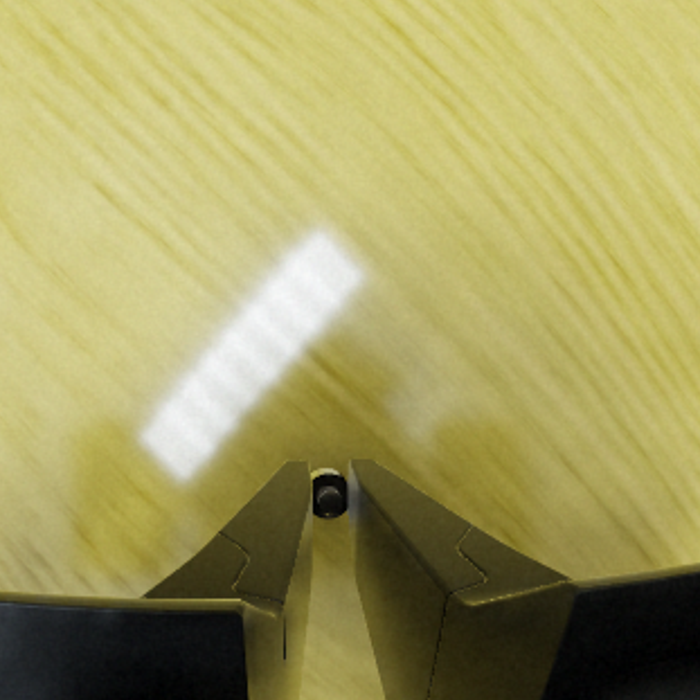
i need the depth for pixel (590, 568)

roughly 14.4cm

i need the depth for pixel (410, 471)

roughly 13.9cm

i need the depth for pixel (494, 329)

roughly 14.3cm

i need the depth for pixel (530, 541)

roughly 14.2cm

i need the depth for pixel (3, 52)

roughly 13.3cm

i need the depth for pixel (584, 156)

roughly 14.9cm

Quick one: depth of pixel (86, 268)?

roughly 13.3cm

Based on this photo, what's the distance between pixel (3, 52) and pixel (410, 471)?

roughly 15.0cm

